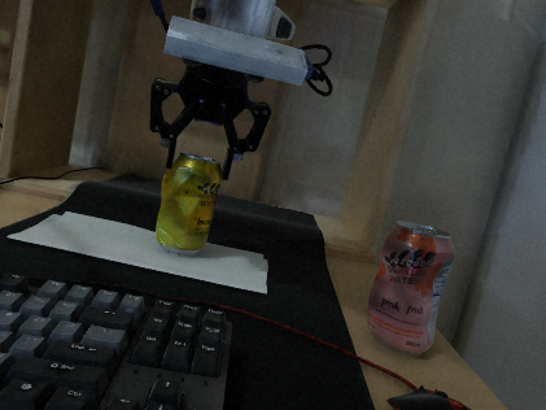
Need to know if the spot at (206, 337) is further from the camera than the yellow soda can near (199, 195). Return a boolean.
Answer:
false
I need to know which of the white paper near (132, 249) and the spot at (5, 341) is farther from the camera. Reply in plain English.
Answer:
I think the white paper near (132, 249).
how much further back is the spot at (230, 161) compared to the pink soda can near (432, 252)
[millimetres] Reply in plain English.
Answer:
I'd say 133 mm.
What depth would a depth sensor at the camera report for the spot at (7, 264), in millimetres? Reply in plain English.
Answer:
Approximately 426 mm.
